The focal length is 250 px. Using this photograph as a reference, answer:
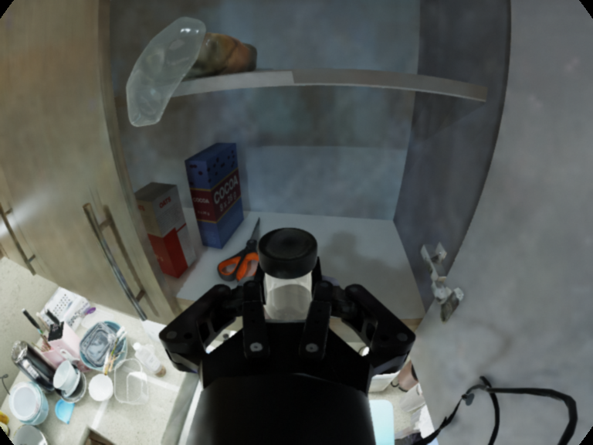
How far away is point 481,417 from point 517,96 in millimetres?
312

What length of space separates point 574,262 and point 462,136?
0.208 metres

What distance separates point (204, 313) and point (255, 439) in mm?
93

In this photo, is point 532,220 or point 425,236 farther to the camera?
point 425,236

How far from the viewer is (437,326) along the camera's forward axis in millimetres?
269

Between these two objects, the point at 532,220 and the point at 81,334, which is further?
the point at 81,334

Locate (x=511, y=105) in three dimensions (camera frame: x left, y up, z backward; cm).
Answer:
(-18.9, 10.3, -14.2)

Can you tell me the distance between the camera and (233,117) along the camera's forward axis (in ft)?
1.511

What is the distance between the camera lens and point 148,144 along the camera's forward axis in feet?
1.656

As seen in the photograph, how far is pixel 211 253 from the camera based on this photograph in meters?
0.445

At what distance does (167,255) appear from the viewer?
0.355 metres

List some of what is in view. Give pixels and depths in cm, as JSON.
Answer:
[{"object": "blue package", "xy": [220, 173], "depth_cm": 41.0}, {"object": "scissors", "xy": [252, 249], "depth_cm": 43.8}]

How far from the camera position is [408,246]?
0.435 metres

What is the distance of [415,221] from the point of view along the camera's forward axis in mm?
409

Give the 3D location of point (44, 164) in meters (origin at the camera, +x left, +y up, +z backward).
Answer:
(0.365, 0.084, -0.218)

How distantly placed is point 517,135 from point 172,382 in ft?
3.794

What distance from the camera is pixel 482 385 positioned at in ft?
0.509
